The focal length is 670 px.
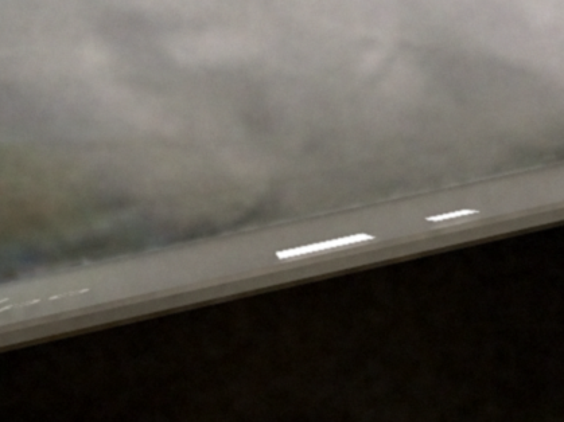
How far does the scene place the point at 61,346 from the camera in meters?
0.12

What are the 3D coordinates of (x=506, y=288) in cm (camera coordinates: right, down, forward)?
(4.3, 1.5, 12.5)

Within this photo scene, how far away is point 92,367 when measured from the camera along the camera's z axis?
0.12 metres

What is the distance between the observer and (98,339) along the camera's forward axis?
12.0 centimetres

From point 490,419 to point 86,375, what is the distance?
2.97 inches

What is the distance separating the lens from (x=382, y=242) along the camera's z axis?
53mm

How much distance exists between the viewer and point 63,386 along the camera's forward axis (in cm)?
12.0

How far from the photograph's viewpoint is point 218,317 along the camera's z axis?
12.2 cm

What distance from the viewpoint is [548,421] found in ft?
0.42

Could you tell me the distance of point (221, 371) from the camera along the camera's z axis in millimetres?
122

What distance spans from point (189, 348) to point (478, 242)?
0.08 meters

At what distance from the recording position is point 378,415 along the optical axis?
12.4cm

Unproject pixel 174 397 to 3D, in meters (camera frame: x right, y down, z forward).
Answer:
(-0.019, 0.034, 0.122)

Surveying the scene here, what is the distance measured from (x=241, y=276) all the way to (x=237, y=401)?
7.6cm

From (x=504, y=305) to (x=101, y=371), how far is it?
0.247 ft

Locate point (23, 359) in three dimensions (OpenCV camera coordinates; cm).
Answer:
(-4.5, 2.6, 12.0)
